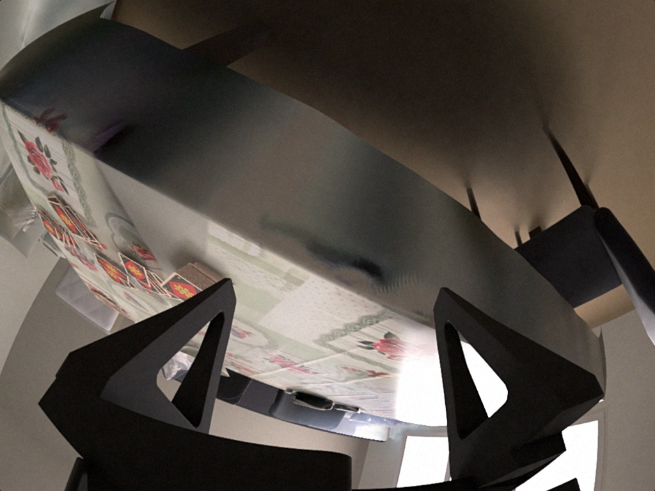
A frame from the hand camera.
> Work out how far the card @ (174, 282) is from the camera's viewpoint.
11.9 inches
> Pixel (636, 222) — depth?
32.0 inches
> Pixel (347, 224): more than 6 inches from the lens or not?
yes
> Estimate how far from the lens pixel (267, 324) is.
16.4 inches
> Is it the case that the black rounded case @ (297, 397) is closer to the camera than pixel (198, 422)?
no
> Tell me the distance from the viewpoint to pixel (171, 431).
1.4 inches
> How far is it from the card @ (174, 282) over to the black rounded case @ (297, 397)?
33.1 inches
